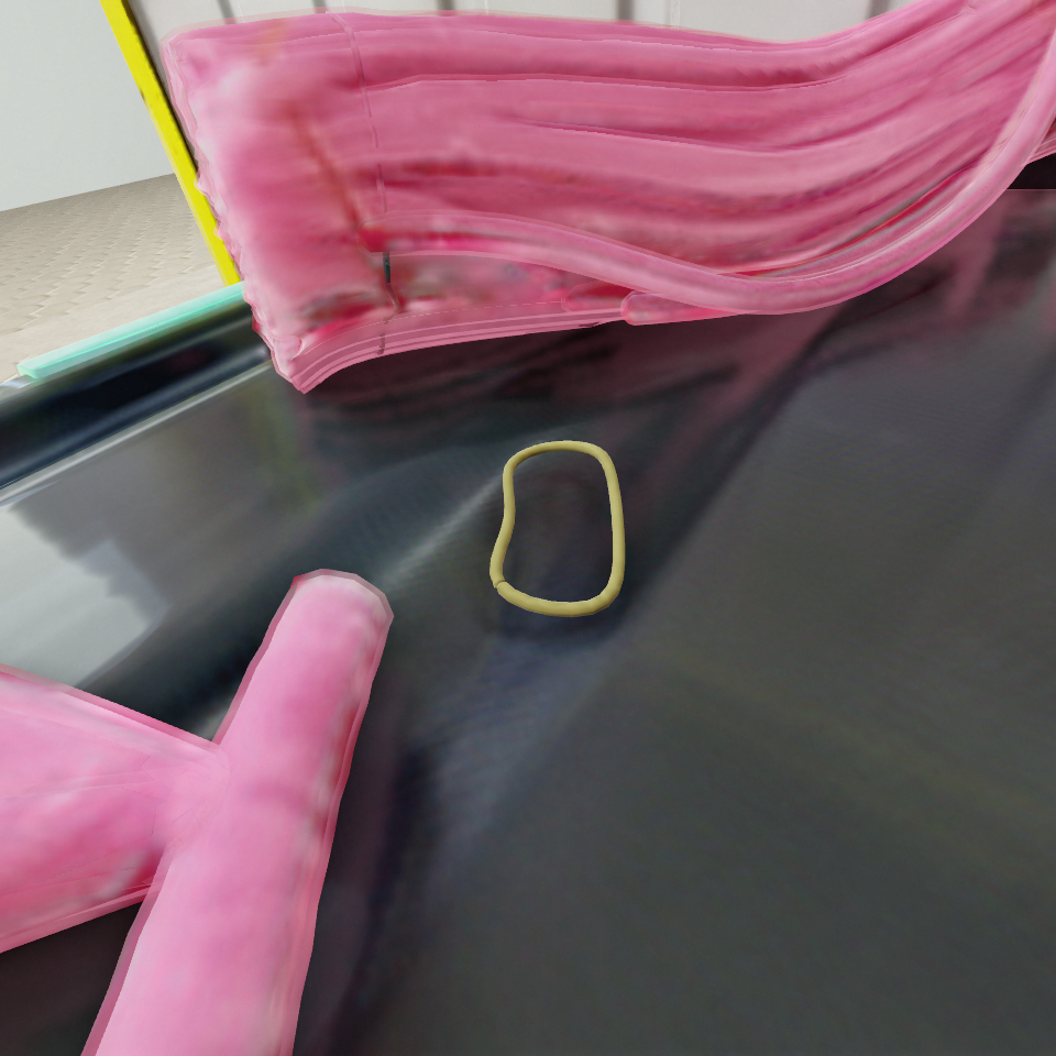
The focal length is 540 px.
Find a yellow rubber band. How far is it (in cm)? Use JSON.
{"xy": [615, 495], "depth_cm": 8.0}
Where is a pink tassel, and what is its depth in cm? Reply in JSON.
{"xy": [171, 817], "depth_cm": 4.1}
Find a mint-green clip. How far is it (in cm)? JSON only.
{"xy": [136, 328], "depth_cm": 15.5}
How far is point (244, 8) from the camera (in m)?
0.404
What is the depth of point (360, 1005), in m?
0.041
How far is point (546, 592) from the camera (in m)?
0.075
